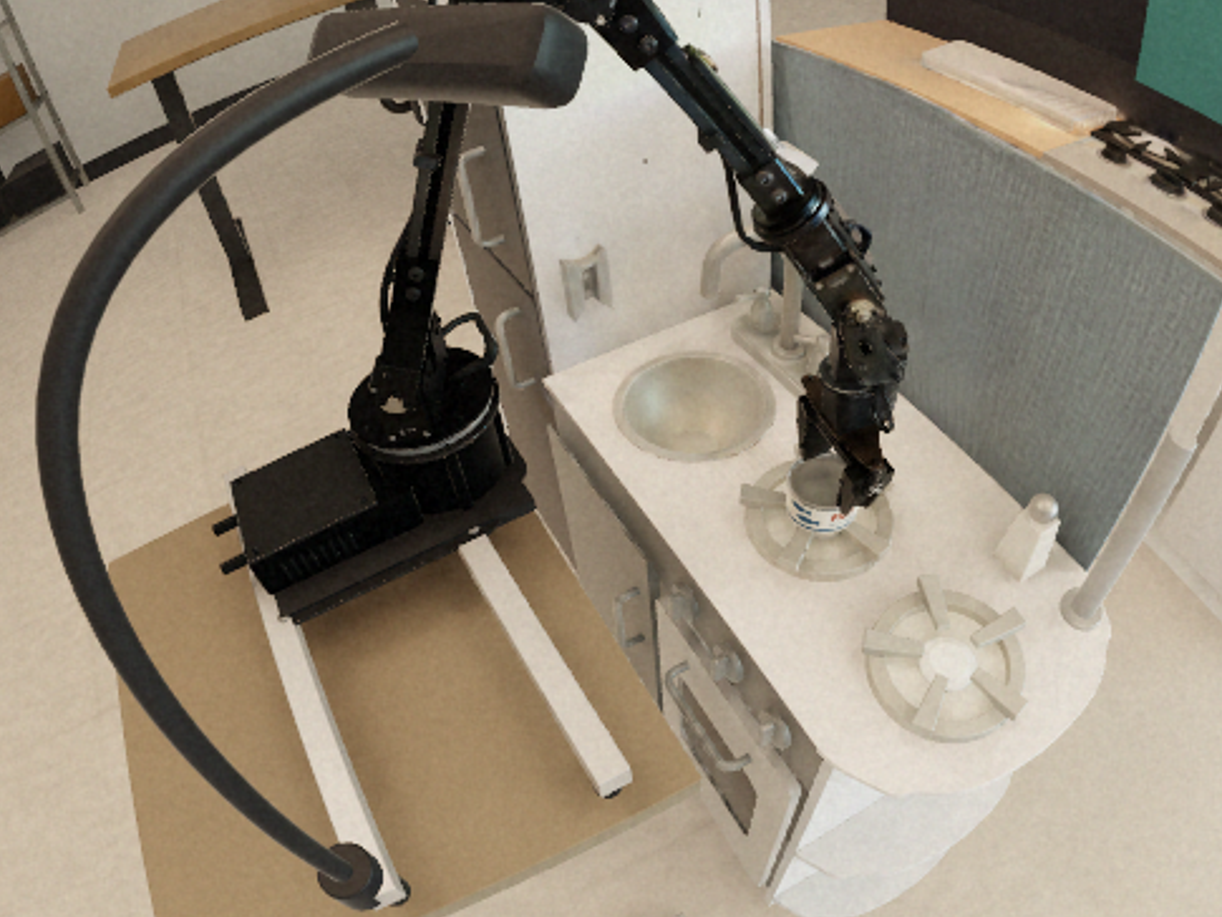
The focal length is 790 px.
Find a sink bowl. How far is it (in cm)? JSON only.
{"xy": [724, 419], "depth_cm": 81.5}
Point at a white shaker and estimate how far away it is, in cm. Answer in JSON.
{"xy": [1041, 520], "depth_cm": 53.5}
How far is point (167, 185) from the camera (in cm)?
15.7
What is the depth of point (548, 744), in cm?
47.3
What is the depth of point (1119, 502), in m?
0.508
